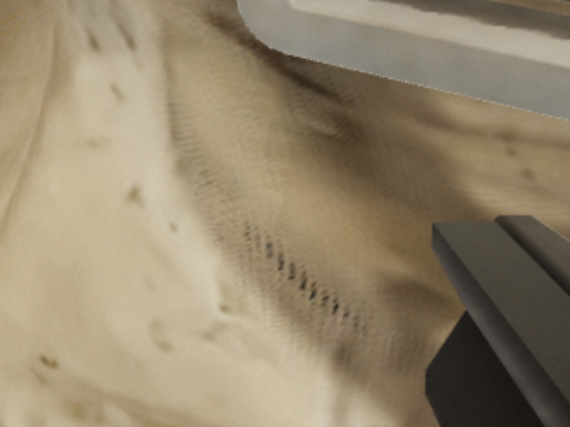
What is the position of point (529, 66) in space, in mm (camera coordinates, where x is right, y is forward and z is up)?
(42, 177, 26)

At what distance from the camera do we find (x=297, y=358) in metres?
0.286

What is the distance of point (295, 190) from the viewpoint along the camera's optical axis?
0.931 ft

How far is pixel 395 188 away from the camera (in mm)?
310

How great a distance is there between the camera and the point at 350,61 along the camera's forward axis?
19.4cm

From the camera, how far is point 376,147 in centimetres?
30.3

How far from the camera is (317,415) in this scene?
0.288 m

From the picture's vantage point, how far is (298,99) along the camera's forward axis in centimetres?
27.9

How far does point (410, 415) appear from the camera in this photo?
1.005ft

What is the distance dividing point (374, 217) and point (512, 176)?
0.143 feet

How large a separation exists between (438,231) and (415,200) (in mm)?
201

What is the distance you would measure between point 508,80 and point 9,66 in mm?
306

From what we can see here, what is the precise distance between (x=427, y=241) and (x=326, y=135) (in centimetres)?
5.6

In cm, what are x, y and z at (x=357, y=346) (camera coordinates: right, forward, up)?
(2.1, 30.0, -3.9)

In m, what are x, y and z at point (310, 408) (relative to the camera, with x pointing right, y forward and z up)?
(0.007, 0.287, -0.055)

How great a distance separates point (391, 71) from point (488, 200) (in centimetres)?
14.2

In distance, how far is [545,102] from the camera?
17.9 cm
